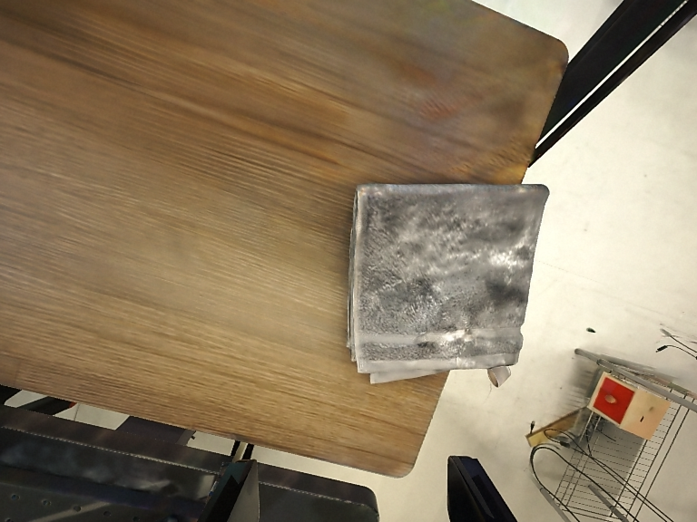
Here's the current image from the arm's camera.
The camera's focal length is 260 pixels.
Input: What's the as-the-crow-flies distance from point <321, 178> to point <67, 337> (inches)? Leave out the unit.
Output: 10.5
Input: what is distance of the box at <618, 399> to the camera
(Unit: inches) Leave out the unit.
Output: 33.6
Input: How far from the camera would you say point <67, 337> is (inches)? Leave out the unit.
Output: 9.0
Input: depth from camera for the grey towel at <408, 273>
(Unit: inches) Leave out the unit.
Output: 8.5
